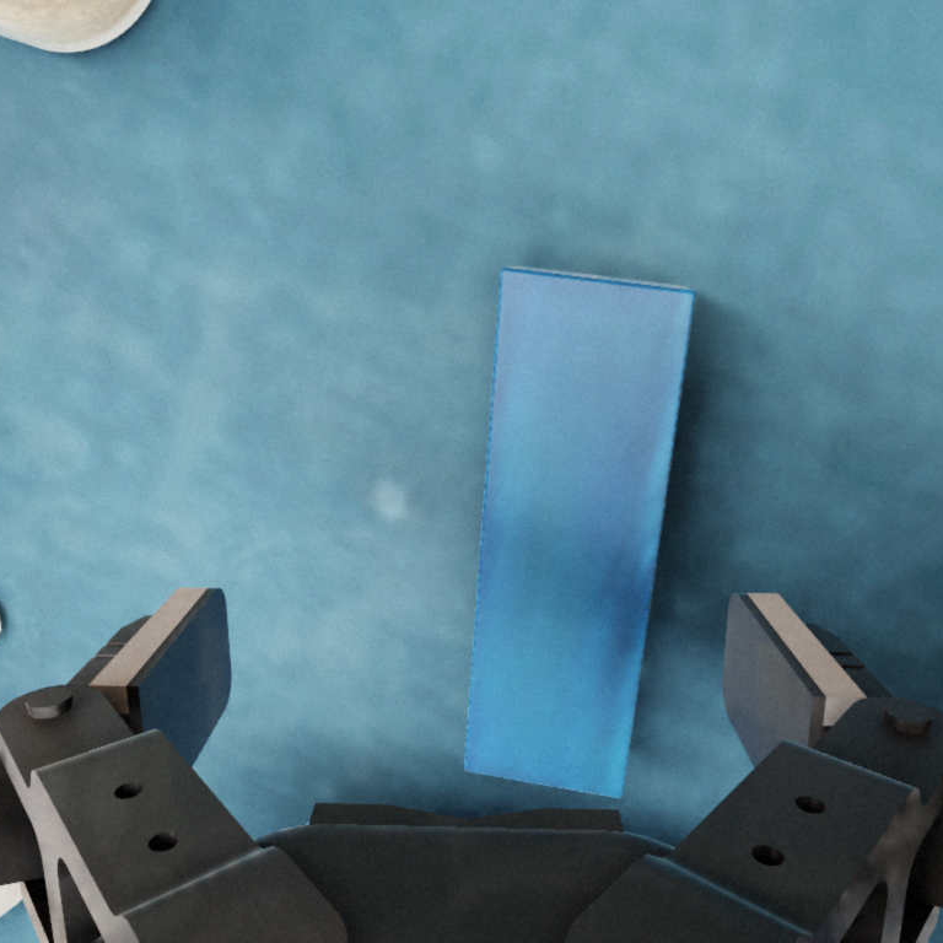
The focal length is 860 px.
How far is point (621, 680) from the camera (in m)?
0.26
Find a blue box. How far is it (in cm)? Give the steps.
Pixel: (549, 420)
Edges: (527, 781), (599, 275)
Apparent size = √((599 − 527)² + (781 − 275)²) = 511 px
Physical size ≈ 15.8 cm
Depth = focal length × physical size / apparent size = 860 × 15.8 / 511 = 26.6 cm
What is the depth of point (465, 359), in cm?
28.6
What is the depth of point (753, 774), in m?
0.08
